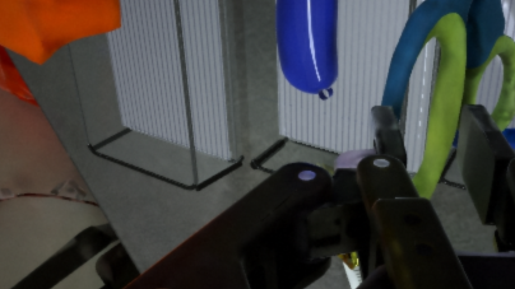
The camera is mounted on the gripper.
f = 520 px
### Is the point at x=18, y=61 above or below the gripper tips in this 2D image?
above

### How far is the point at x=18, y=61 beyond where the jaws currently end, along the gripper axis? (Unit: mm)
265

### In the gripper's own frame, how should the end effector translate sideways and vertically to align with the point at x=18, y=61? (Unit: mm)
left 306 and down 65

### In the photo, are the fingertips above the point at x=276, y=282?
yes

